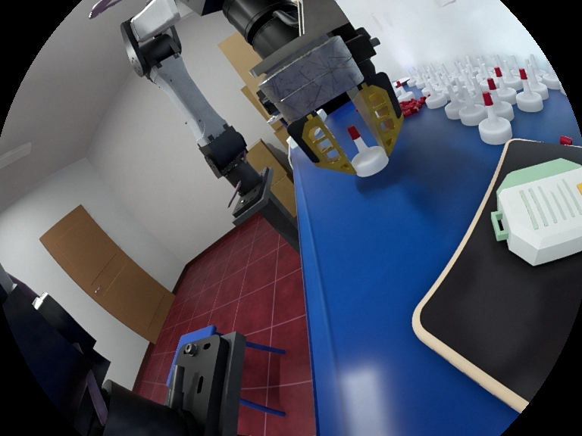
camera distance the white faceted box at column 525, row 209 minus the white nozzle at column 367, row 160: -4.4 inches
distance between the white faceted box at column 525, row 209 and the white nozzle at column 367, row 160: 4.8 inches
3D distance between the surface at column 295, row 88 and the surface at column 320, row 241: 5.0 inches
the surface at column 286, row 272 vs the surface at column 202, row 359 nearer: the surface at column 202, row 359
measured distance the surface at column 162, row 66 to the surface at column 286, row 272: 57.2 inches
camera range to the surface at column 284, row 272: 60.4 inches
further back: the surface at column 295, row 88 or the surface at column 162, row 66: the surface at column 162, row 66
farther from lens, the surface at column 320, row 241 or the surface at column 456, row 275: the surface at column 320, row 241
